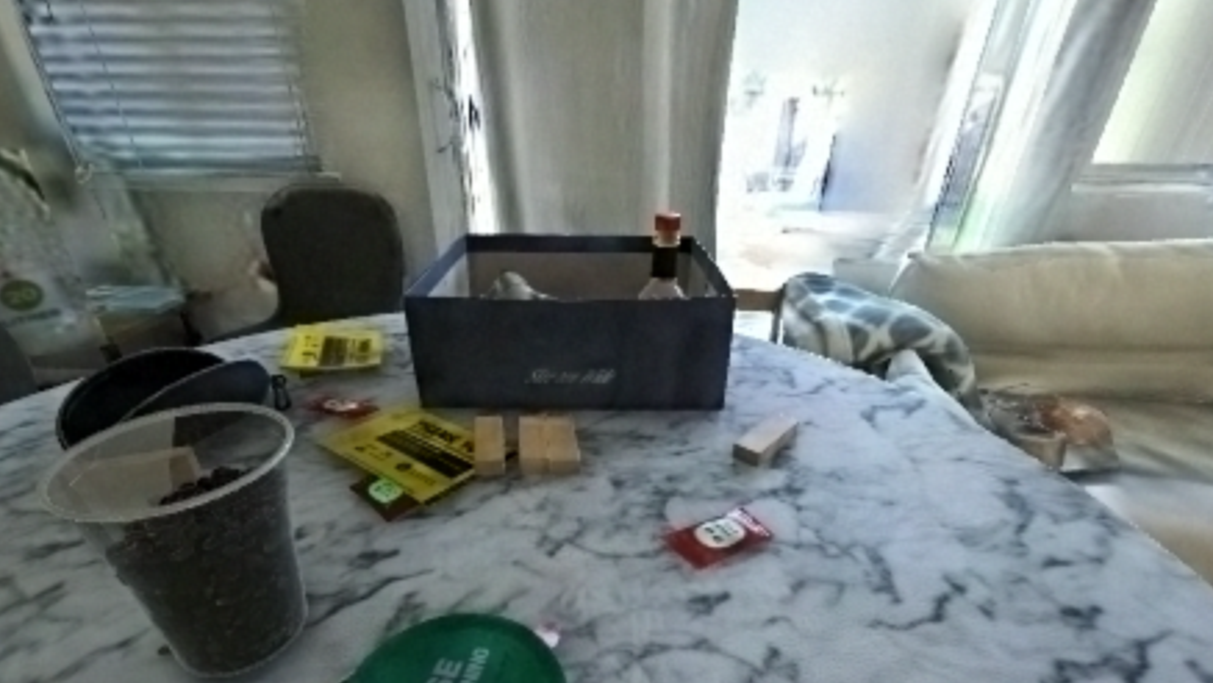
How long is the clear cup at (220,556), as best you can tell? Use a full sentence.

Physically, the clear cup at (220,556) is about 0.141 meters in length.

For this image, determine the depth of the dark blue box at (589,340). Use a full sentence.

The camera sees the dark blue box at (589,340) at a depth of 0.506 meters.

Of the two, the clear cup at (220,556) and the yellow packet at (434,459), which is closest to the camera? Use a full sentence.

Checking the clear cup at (220,556) against the yellow packet at (434,459), the one with less depth is the clear cup.

